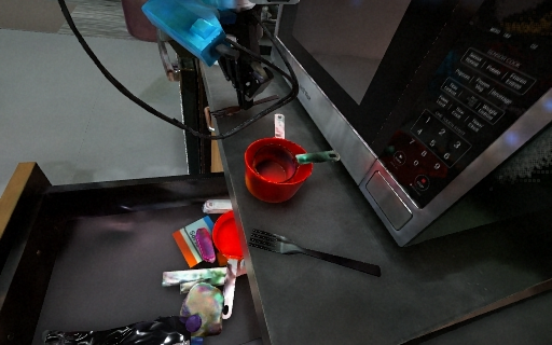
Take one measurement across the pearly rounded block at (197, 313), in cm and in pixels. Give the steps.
True span ≈ 5.5 cm
Edge pixels: (180, 311), (222, 316)
Apparent span = √((222 − 180)² + (316 − 311)²) = 42 px
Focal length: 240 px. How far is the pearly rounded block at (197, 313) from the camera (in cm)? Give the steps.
Distance = focal length × true span ÷ apparent span = 240 × 5.5 ÷ 42 = 31.4 cm
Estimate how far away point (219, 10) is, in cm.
30.1
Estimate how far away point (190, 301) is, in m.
0.319
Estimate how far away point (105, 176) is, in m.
1.312
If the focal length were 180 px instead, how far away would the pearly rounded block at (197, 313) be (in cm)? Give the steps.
Distance = focal length × true span ÷ apparent span = 180 × 5.5 ÷ 42 = 23.6 cm
